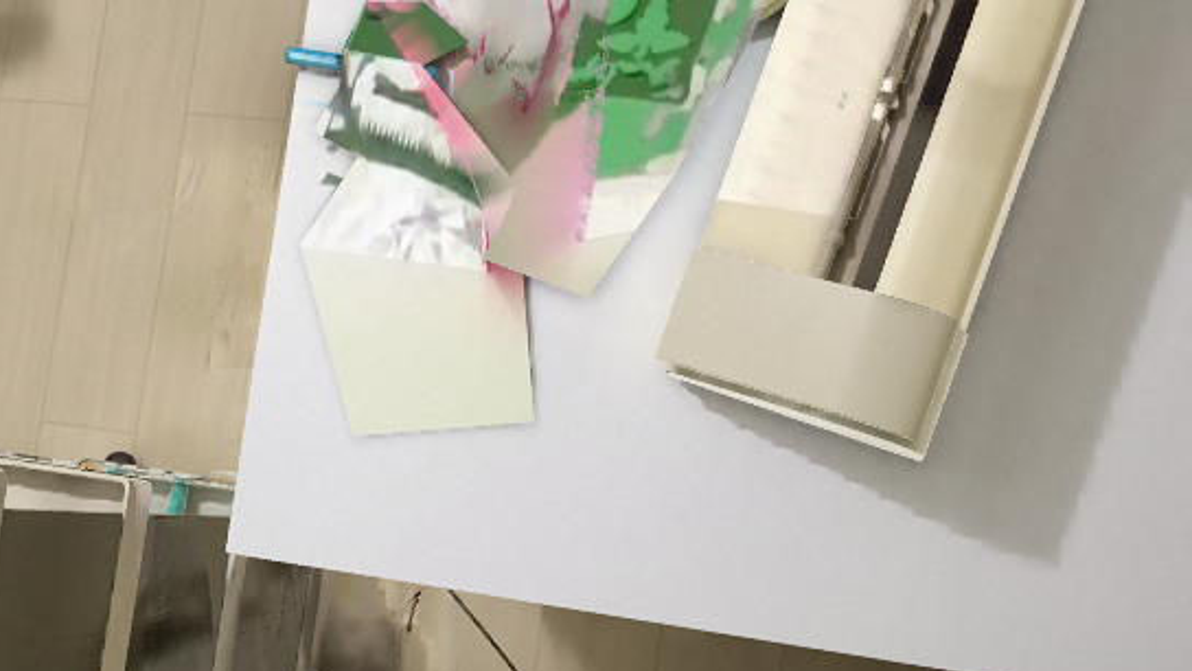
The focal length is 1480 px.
- Would you mind estimating how wide the white card offcut near (406, 325) is? (Unit: mm)
- Approximately 167mm.
- Is the white cutting machine near (914, 215) or the white card offcut near (406, 325) the nearer one?
- The white cutting machine.
- Between the white cutting machine near (914, 215) and the white card offcut near (406, 325), how far is it? (Unit: mm)
- Approximately 410mm.
- how long the white card offcut near (406, 325) in real life
(Unit: mm)
- Approximately 300mm.
